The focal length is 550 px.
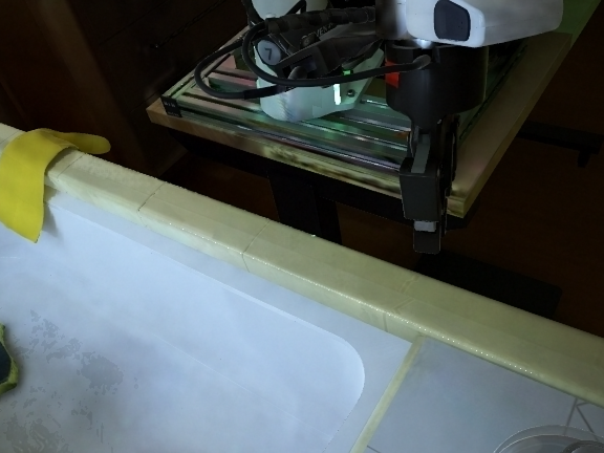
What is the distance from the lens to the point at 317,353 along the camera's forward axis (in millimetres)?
537

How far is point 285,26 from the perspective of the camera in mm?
391

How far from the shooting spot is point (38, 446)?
63.6 centimetres

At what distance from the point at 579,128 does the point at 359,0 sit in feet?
4.685

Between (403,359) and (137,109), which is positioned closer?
(403,359)

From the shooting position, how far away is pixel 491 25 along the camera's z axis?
0.329 meters

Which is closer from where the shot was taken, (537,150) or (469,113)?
(469,113)

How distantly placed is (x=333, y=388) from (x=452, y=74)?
32.3 cm

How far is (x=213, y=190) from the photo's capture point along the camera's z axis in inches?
82.02

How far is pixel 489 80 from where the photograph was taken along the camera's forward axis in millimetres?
807

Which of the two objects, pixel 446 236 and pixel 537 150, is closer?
pixel 446 236

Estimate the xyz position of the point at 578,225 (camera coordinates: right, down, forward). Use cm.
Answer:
(82.2, -0.2, 169.7)

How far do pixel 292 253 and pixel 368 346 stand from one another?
11.5 centimetres

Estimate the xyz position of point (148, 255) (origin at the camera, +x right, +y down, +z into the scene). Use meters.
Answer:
(-0.179, 0.034, 0.630)

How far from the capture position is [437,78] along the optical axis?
0.395 meters

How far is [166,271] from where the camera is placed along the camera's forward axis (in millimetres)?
625

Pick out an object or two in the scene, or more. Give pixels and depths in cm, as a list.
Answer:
- yellow glove [17,195]: 72.5 cm

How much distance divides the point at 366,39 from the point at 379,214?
18.25 inches
